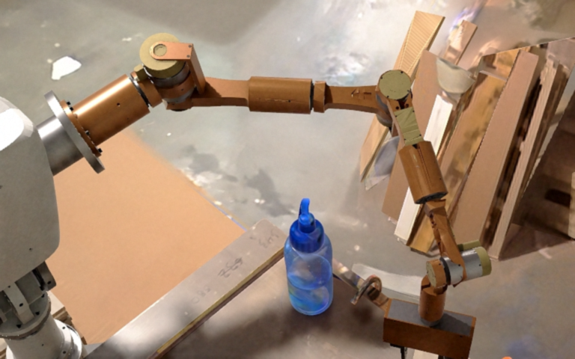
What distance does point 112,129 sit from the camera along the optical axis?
1352 mm

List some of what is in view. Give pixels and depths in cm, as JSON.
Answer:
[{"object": "blue water bottle", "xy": [315, 289], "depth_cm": 152.7}]

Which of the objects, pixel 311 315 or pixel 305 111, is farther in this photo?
pixel 311 315

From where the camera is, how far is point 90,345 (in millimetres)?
2132

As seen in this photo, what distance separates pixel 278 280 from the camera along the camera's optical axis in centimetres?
166.9

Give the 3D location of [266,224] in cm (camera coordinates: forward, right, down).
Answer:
(175.9, -4.9, 10.2)

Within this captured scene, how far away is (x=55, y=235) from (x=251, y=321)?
45.2cm

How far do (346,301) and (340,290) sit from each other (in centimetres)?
2.9

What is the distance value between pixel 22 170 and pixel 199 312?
53.2cm

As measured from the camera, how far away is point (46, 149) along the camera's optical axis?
1.31m

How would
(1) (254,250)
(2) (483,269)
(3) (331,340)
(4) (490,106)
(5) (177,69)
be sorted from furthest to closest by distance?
(4) (490,106)
(1) (254,250)
(3) (331,340)
(5) (177,69)
(2) (483,269)

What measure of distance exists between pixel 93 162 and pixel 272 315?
52.1 centimetres

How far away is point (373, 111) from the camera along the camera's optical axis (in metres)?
1.41

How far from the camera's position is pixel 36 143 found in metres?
1.24

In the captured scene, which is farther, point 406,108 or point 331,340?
point 331,340

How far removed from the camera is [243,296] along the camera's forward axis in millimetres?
1646

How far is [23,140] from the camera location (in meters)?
1.22

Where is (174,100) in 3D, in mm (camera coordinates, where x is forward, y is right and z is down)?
(1410, -207, -144)
